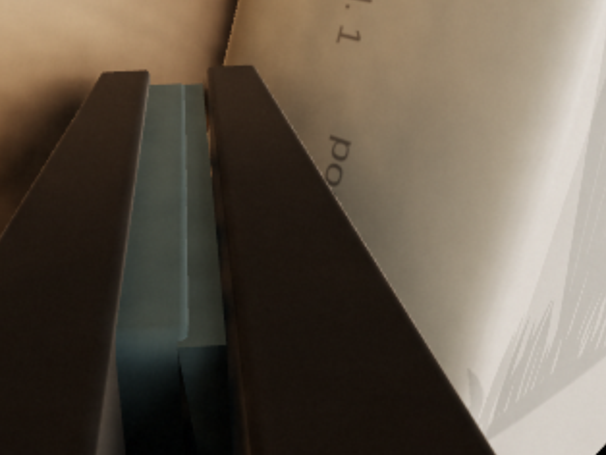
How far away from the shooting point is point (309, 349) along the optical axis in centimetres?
3.0

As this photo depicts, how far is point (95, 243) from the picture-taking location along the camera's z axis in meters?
0.037

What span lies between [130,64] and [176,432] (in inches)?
1.96

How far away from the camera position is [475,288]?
2.78 inches

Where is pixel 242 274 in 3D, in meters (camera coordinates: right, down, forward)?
(-0.003, 0.002, 0.035)

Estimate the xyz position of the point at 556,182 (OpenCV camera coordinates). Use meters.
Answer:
(0.022, -0.004, 0.070)

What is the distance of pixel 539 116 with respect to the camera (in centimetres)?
6.6

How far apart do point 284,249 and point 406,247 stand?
0.036m

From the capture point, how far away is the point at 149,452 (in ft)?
0.113

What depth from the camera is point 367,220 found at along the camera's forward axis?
0.073m

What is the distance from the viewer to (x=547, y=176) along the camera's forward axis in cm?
6.8

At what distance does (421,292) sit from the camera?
0.072 metres

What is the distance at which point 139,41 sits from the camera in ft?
0.247

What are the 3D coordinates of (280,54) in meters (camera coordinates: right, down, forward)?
(-0.002, -0.017, 0.077)
